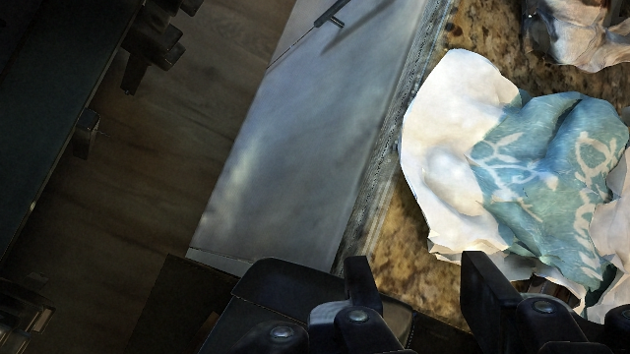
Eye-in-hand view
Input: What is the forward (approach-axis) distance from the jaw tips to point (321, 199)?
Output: About 33.4 centimetres.
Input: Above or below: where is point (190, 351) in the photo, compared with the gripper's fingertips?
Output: In the photo, point (190, 351) is below the gripper's fingertips.
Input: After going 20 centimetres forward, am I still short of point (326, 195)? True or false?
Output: True.
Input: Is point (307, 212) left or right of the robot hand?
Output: The answer is left.
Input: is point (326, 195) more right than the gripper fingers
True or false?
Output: False.
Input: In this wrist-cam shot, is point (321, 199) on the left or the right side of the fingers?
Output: Pretty sure it's left.
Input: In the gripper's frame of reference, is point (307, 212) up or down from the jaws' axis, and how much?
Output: The gripper's vertical error to point (307, 212), expressed in its own frame, is 8.9 centimetres down.
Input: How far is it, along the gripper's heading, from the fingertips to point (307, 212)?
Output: 34.7 centimetres more.
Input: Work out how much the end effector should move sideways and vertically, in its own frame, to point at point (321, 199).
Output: The gripper should go 2.1 centimetres to the left and 7.1 centimetres down.
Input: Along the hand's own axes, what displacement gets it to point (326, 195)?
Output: The fingertips will meet point (326, 195) after a gripper-frame move of 1.6 centimetres to the left, 6.5 centimetres down and 32.8 centimetres forward.
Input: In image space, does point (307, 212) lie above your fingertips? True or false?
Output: True.
